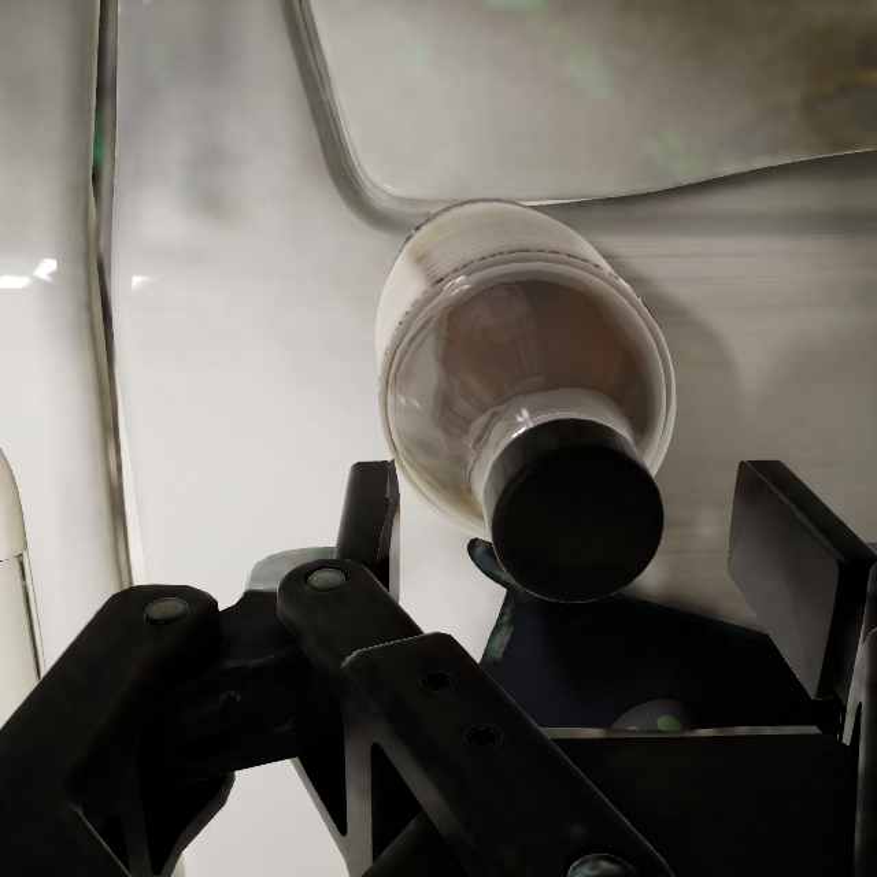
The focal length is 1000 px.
the spot at pixel (729, 422) depth (from camera): 36.0 cm
required lateral move for the spot at pixel (632, 177): Right
the spot at pixel (735, 289) forward separation from the gripper tips along the approach axis: 17.7 cm
the spot at pixel (729, 422) left/right of gripper: Right
